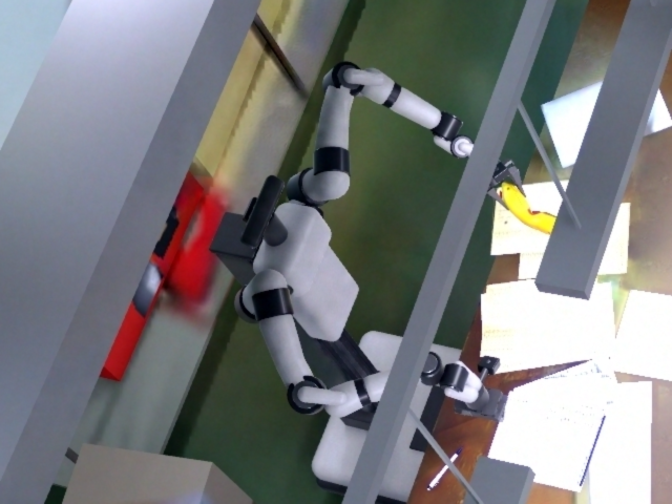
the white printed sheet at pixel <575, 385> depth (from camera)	4.29 meters.
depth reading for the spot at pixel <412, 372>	3.05 meters.
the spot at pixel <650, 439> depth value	4.16 meters.
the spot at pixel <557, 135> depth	4.65 meters.
